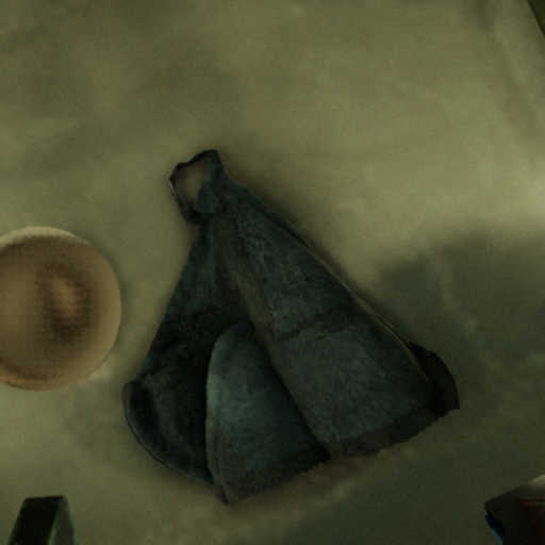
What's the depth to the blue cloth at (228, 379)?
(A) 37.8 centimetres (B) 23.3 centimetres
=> A
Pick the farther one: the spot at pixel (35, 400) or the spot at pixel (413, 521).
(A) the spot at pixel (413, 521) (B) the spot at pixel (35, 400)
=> B
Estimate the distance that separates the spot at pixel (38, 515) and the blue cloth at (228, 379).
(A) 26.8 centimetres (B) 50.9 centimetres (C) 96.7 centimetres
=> A
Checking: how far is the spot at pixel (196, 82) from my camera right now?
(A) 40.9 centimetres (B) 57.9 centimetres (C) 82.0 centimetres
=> A
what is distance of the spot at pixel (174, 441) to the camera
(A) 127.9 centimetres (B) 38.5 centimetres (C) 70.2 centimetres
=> B
